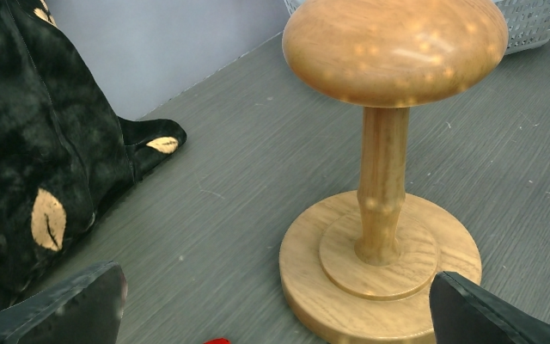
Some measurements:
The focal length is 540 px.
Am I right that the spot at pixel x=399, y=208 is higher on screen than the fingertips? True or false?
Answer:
true
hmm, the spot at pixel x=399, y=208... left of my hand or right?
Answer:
right
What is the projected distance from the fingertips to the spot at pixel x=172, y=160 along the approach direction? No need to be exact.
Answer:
13 inches
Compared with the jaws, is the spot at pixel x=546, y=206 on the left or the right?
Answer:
right
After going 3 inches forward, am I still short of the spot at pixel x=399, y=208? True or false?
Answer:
true
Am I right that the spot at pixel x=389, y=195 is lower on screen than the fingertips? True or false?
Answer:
false
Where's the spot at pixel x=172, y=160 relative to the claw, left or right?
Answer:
left
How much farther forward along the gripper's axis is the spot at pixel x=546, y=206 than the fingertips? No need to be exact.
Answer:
9 inches
